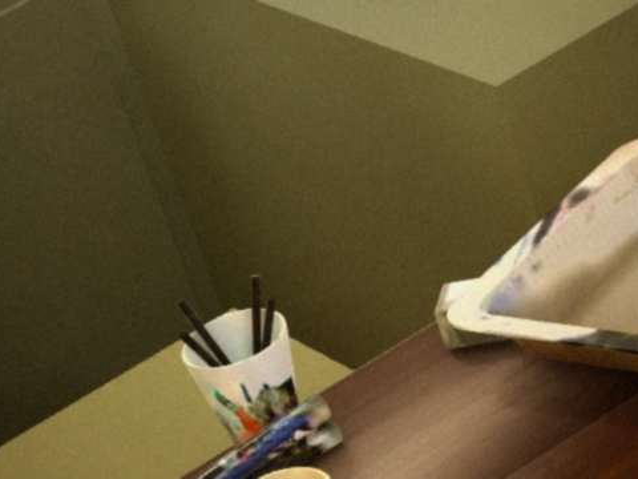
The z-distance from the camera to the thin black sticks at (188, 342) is 2.60 meters.
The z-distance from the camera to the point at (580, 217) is 2.75 meters.
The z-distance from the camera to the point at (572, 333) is 2.56 meters.
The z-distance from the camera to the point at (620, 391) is 2.58 meters.
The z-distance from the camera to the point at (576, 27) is 3.66 meters.
